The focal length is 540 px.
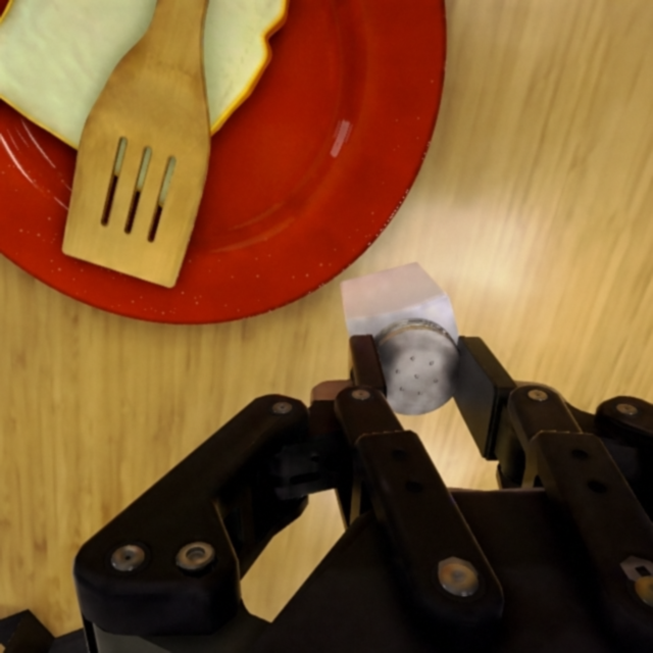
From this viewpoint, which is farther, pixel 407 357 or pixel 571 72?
pixel 571 72

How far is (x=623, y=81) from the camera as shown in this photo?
27.5 cm

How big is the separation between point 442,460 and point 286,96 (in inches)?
9.65

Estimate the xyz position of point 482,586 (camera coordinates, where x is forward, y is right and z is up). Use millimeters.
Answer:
(70, 20, -34)

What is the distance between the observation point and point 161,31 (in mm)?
234

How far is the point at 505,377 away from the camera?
14.1cm

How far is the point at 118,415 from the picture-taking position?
342 mm

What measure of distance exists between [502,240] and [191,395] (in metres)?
0.209

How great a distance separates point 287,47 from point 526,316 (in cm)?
20.0

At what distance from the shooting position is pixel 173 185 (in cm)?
26.5

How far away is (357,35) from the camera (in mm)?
254

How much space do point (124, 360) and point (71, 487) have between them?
0.346ft

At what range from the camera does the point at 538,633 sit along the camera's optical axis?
0.071 meters

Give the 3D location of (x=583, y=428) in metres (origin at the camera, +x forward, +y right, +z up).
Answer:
(0.124, 0.059, -0.023)

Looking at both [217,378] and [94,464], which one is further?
[94,464]

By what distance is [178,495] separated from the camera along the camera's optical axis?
92mm

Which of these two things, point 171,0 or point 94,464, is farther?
point 94,464

